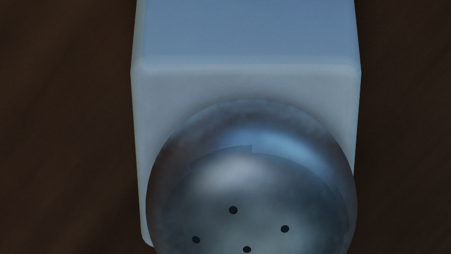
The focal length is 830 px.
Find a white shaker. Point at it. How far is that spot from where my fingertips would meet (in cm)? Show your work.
Where the fingertips would meet: pixel (216, 239), depth ≈ 8.8 cm
White shaker: pixel (245, 178), depth ≈ 8.9 cm
Ahead = object depth − fingertip depth = 8.9 − 8.8 = 0.1 cm
Right of the fingertips ≈ 0.3 cm
Down from the fingertips ≈ -0.6 cm
Straight-line distance = √(ahead² + right² + down²) = √(0.1² + 0.3² + (-0.6)²) = 0.7 cm
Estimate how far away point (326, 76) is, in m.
0.102
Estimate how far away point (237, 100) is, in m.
0.097
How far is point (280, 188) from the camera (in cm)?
8.9
